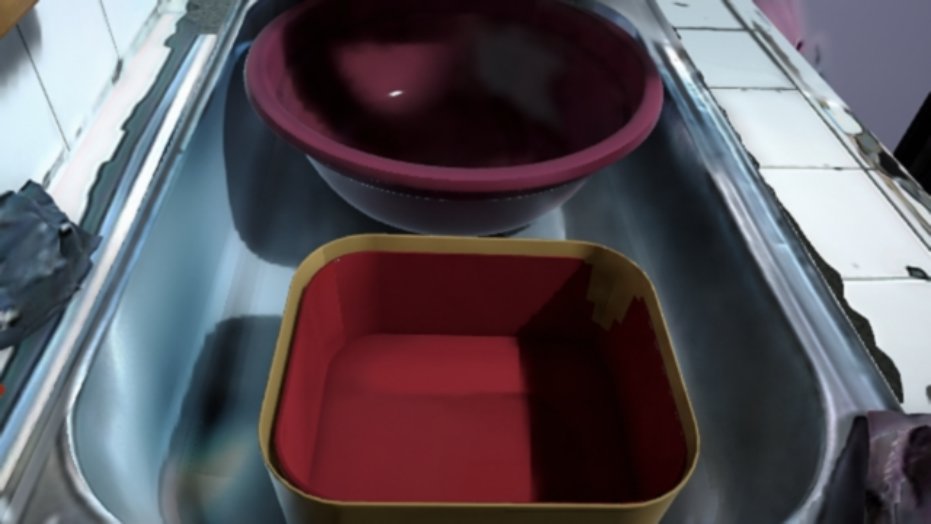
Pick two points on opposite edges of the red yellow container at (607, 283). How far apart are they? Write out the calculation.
True size ~ 21.0 cm
Edges: (267, 379), (682, 379)
Apparent size = 682 - 267 = 415 px
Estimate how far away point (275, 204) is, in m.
0.554
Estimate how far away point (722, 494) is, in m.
0.378
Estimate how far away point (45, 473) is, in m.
0.267
